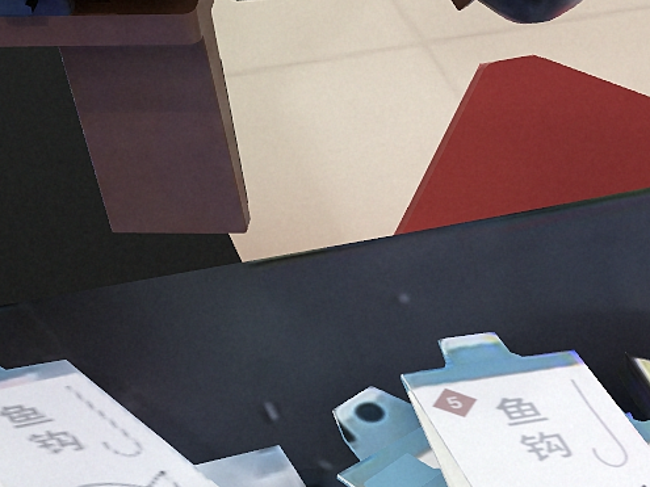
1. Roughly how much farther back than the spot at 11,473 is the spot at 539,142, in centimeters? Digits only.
68.5
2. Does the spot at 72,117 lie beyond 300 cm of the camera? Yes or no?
No
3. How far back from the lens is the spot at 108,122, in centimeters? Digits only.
37.7
